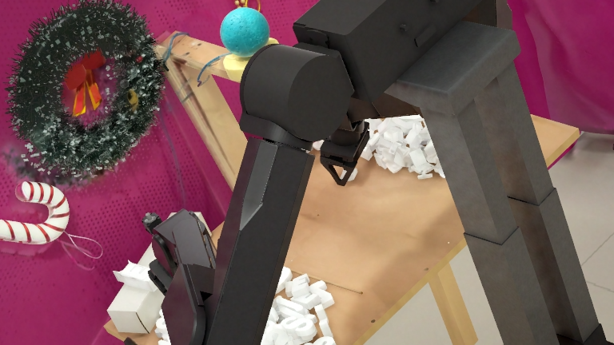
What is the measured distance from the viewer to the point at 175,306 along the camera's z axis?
2.306 meters

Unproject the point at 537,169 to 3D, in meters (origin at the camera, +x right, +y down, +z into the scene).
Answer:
(0.344, -0.004, 2.437)

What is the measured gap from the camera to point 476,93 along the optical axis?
228.1cm

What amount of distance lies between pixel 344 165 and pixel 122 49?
45.8 cm

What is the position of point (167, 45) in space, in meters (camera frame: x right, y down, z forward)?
(-0.256, -0.233, 2.997)

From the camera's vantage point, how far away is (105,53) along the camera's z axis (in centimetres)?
294.6

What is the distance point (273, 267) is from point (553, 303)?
1.901 ft

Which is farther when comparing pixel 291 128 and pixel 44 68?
pixel 44 68

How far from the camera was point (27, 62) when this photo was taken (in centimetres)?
283.9

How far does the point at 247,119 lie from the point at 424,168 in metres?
0.828

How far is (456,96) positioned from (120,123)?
926 millimetres

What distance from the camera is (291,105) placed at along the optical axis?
7.203ft

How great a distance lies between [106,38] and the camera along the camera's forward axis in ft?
9.570

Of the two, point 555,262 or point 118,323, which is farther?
point 118,323

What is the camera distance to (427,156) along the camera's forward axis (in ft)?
10.015

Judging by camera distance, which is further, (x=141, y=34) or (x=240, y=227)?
(x=141, y=34)

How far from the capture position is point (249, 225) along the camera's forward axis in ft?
7.257
